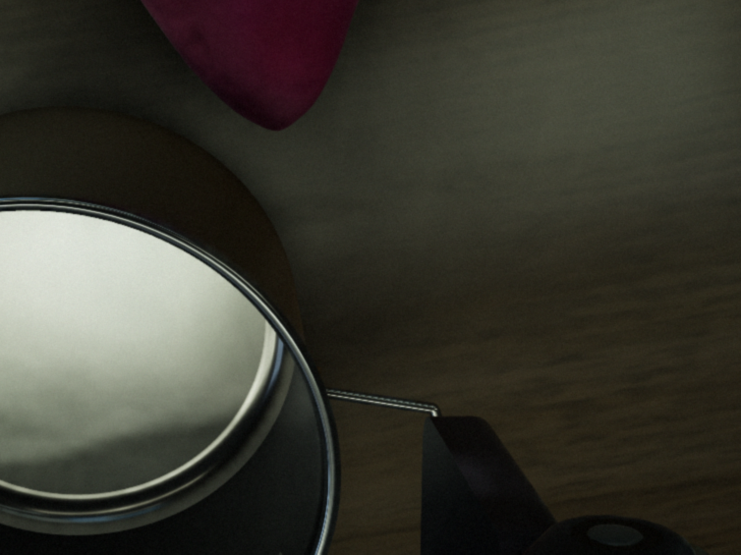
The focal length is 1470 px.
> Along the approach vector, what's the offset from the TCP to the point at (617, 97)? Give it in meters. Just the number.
0.120
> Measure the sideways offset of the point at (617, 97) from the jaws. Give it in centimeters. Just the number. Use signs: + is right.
9.2
